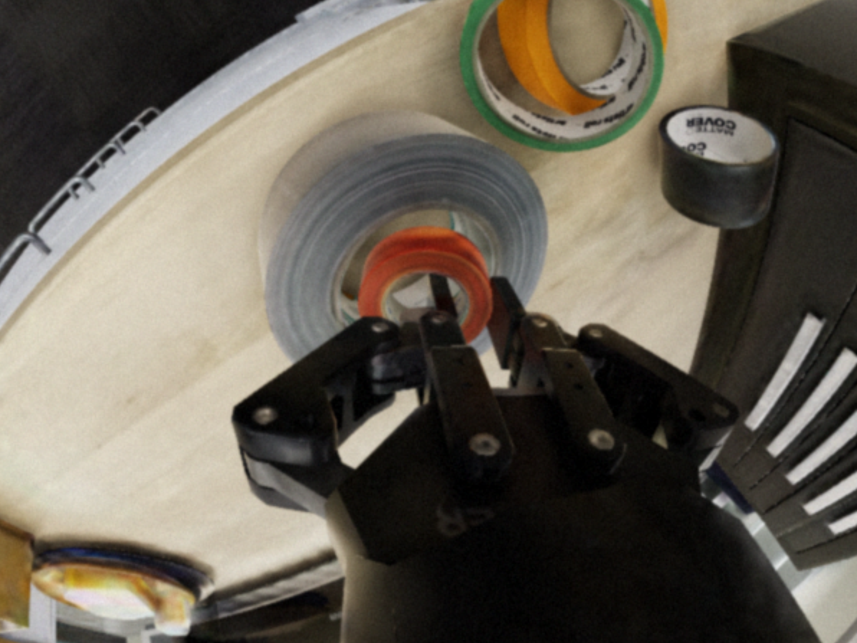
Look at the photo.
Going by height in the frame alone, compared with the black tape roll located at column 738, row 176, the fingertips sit lower.
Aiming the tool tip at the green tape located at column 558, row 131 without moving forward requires 4.8 cm to the right and 6.9 cm up.
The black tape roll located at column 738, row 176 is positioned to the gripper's right.
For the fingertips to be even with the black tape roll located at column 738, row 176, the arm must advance 3.9 cm.
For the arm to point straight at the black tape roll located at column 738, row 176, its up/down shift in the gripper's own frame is 6.1 cm up.
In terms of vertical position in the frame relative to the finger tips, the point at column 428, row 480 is further down.
